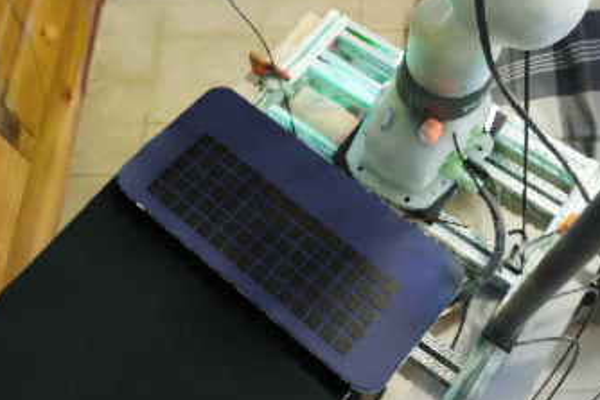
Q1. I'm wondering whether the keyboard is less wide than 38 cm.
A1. Yes

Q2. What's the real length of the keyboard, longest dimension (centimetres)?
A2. 37.1 cm

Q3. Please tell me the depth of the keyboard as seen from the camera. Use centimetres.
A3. 65.0 cm

